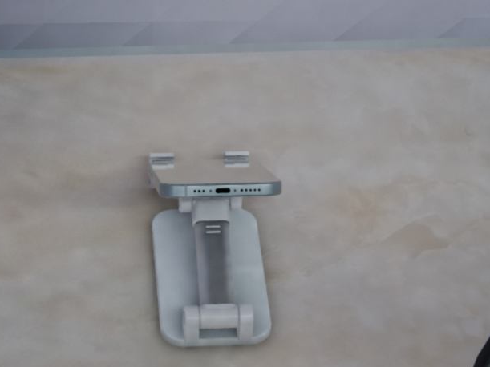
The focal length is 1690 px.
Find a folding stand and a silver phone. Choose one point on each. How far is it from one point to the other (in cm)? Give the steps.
Folding stand: at (228, 260), depth ≈ 102.4 cm
Silver phone: at (210, 183), depth ≈ 97.2 cm
Offset across the image ≈ 4.6 cm
Depth offset = 102.4 − 97.2 = 5.2 cm
Straight-line distance = √(offset across the image² + depth offset²) = √(4.6² + 5.2²) = 6.9 cm
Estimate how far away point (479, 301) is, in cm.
106.5
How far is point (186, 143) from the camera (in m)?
1.15
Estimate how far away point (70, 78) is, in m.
1.18
